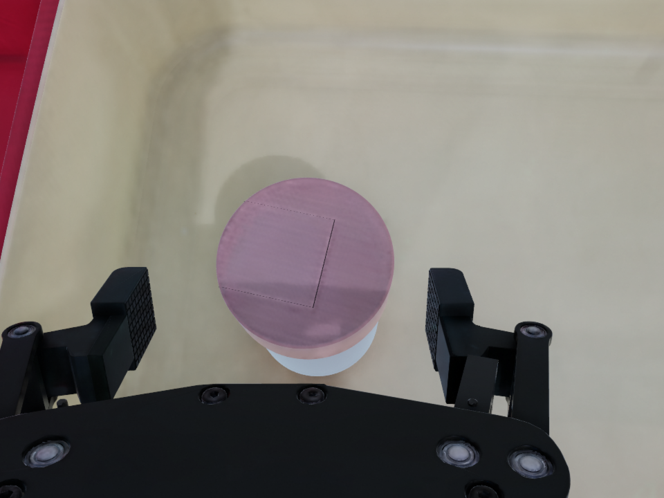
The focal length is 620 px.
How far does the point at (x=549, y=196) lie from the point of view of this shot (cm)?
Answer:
Measured from the camera, the point at (x=549, y=196) is 26.3 centimeters away.
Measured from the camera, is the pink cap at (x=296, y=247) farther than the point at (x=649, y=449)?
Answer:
no
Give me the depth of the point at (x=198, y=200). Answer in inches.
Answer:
The distance between the lens and the point at (x=198, y=200) is 10.5 inches.
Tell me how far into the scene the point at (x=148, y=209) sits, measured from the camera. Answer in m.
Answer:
The point at (x=148, y=209) lies at roughly 0.262 meters from the camera.
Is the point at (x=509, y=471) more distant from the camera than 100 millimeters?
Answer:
no
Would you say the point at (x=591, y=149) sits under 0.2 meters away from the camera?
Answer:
no
